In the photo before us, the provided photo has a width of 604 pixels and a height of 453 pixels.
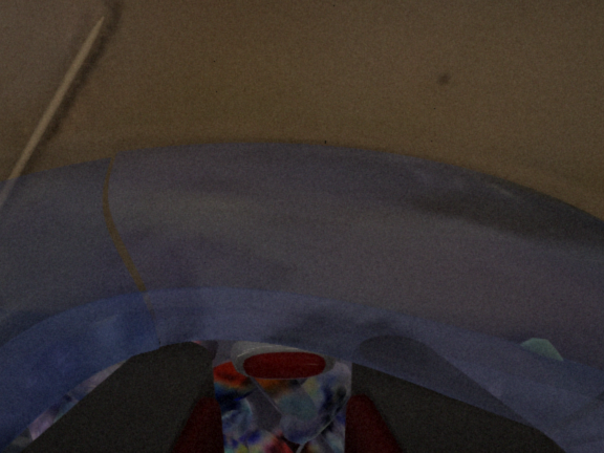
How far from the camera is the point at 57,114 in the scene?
120 mm

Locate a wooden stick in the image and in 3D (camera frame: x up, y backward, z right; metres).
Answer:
[85,50], at (0.037, -0.112, -0.046)

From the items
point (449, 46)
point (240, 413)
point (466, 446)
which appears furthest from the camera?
point (240, 413)

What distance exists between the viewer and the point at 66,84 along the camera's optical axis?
0.12m

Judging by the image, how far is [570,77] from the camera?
0.403ft

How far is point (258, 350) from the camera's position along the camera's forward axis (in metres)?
0.13

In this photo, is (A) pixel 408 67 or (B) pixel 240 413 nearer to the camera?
(A) pixel 408 67

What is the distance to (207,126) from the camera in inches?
4.83

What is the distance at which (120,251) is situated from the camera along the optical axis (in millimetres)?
135

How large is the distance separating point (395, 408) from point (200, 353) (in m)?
0.04

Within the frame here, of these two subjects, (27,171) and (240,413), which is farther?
(240,413)

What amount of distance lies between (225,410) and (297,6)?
0.10 metres

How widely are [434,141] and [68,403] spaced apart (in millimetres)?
119

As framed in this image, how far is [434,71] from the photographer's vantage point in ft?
0.40

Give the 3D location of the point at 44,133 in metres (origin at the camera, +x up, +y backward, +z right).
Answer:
(0.021, -0.121, -0.059)

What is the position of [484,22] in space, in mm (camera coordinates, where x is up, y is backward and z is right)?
(43, -117, 38)

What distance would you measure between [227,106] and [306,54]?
0.02 meters

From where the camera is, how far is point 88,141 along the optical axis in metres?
0.12
